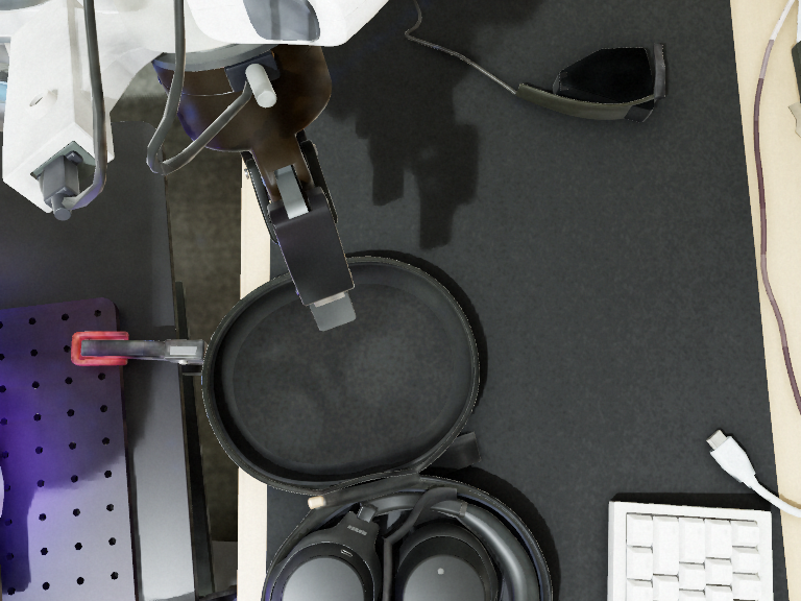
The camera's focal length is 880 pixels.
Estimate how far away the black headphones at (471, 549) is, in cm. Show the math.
Physical span ~ 9.1 cm
Edge pixels: (399, 549), (524, 549)
Span in the image = 524 - 399 = 125 px
Distance from the camera = focal length * physical span / span in the image = 880 * 9.1 / 125 = 64.1 cm
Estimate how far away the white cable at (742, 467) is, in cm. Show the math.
Physical span ~ 7.7 cm
Edge pixels: (711, 435), (781, 509)
Span in the image = sqrt((781 - 711)**2 + (509 - 435)**2) = 102 px
Distance from the camera = focal length * physical span / span in the image = 880 * 7.7 / 102 = 66.4 cm
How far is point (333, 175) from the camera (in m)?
0.716
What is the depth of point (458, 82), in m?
0.740
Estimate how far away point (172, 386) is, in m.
0.707
